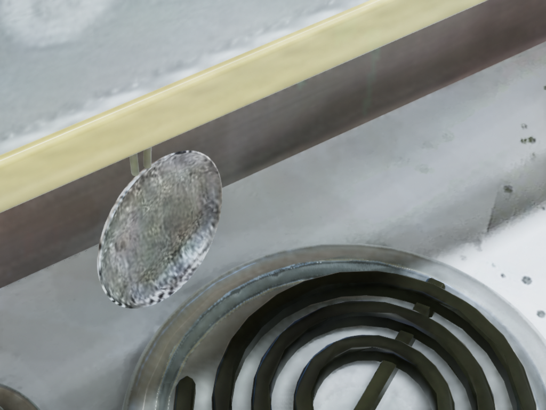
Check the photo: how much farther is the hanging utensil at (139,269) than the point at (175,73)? The camera's distance to the hanging utensil at (139,269) is greater than its distance to the point at (175,73) by 7.9 inches.
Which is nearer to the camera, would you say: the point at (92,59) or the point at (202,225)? Looking at the point at (92,59) and the point at (202,225), what sits nearer the lens is the point at (92,59).
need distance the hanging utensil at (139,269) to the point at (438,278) Straight-line distance, the hanging utensil at (139,269) to the point at (438,278): 4.4 inches.
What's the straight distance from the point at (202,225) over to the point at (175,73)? A string stretched from the point at (202,225) to the point at (175,73) would measure 8.5 inches.
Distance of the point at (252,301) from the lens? The point at (252,301) sits 17.6 inches from the camera.
